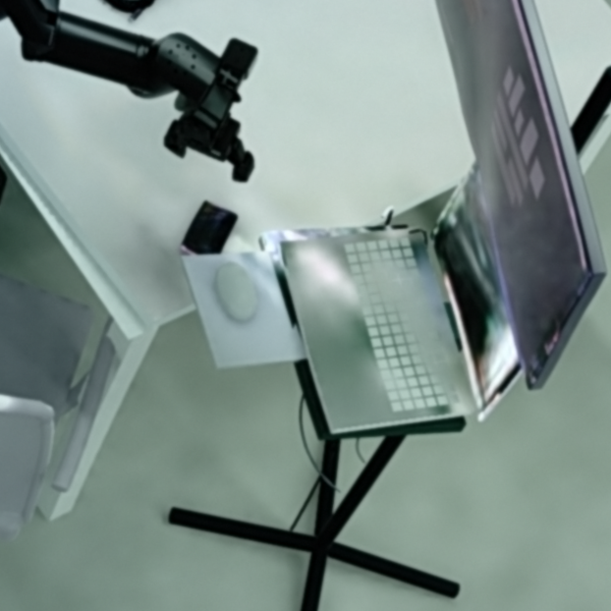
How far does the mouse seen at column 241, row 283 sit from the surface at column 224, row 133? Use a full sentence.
The straight-line distance between the surface at column 224, row 133 and the mouse seen at column 241, row 283 is 0.23 metres.

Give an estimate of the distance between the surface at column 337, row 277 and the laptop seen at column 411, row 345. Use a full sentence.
As the crow flies, the surface at column 337, row 277 to the laptop seen at column 411, row 345 is 0.15 metres.

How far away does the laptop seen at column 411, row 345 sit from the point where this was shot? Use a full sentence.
The distance from the camera to the laptop seen at column 411, row 345 is 3.07 metres.

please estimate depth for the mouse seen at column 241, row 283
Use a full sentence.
The mouse seen at column 241, row 283 lies at roughly 3.03 metres from the camera.

